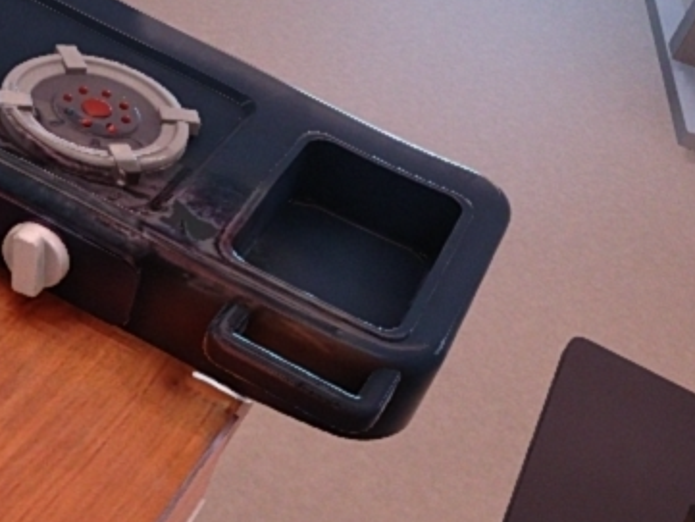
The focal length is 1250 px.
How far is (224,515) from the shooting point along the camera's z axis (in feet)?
4.50

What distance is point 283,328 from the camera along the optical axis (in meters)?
0.46

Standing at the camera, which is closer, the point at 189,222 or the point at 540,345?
the point at 189,222

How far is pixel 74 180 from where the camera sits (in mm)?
483

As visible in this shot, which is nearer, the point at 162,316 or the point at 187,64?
the point at 162,316

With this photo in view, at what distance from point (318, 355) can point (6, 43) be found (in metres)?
0.20

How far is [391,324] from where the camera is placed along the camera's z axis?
1.723 ft

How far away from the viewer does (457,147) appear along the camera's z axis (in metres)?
2.16

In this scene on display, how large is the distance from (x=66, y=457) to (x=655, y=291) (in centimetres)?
169.6

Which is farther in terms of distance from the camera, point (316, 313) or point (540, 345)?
point (540, 345)

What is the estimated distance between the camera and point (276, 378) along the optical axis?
0.44m

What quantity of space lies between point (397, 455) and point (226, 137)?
1046 millimetres

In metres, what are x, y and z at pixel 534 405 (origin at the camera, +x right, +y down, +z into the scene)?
(0.251, 0.195, 1.702)

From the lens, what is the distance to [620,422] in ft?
1.84

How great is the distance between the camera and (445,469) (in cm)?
154.8

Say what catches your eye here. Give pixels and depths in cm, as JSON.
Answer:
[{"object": "dark blue toy stove", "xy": [89, 118], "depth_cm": 50.8}]

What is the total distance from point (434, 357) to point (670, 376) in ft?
4.79

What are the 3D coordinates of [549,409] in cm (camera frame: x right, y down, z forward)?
(8.8, 6.5, 55.0)
